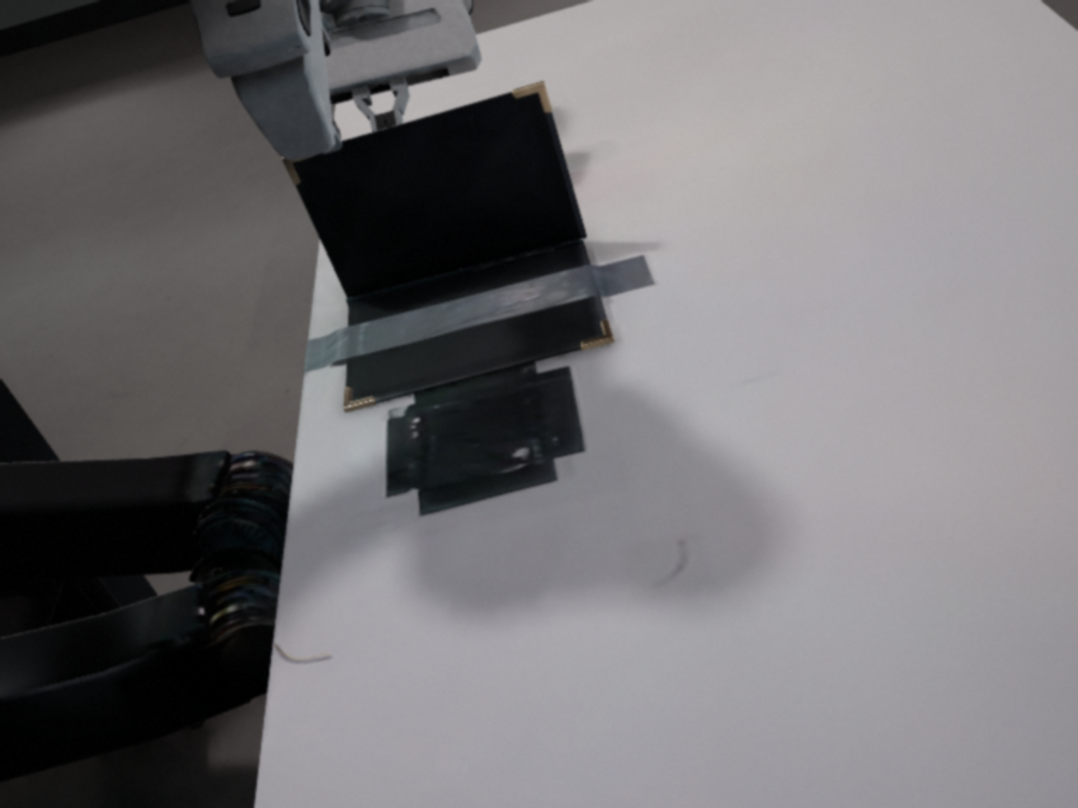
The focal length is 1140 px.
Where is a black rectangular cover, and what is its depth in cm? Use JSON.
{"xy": [376, 379], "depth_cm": 96.3}
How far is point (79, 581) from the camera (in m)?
1.490
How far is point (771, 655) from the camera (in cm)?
66.4
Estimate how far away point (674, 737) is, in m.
0.640
